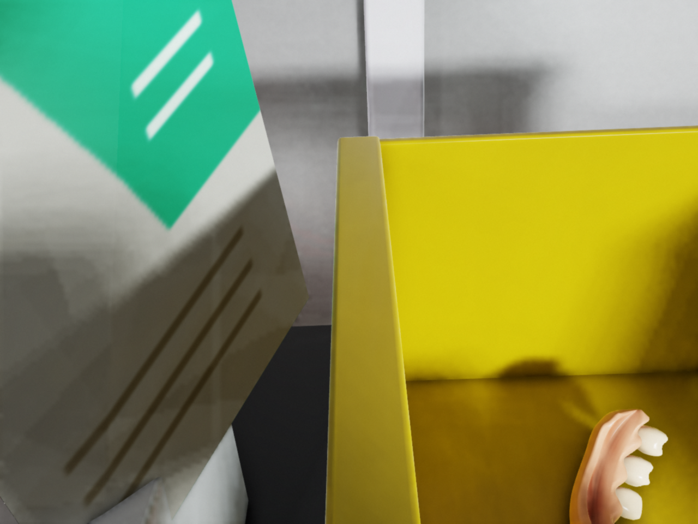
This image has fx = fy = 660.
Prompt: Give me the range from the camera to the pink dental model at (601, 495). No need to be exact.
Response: 6 inches

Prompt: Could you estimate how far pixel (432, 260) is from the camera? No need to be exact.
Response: 7 inches

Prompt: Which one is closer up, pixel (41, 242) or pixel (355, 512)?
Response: pixel (355, 512)

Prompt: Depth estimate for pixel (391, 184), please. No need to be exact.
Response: 6 inches

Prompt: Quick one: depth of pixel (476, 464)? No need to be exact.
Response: 7 inches

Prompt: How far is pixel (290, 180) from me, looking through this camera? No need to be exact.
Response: 12 inches

